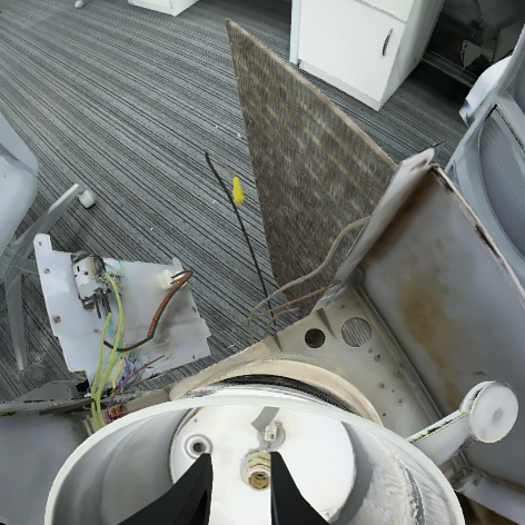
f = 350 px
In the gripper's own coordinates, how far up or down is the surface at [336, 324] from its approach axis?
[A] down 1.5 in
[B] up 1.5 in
[A] down 1.5 in
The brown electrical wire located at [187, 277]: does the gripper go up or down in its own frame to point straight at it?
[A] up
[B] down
[B] down
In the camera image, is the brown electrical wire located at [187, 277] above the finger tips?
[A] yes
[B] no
[A] yes
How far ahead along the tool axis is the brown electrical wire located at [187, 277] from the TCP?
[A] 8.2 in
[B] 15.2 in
[B] 15.2 in
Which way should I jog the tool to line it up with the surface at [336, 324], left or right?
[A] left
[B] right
[B] right
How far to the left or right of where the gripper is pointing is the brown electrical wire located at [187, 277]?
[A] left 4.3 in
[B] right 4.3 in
[A] left 4.3 in
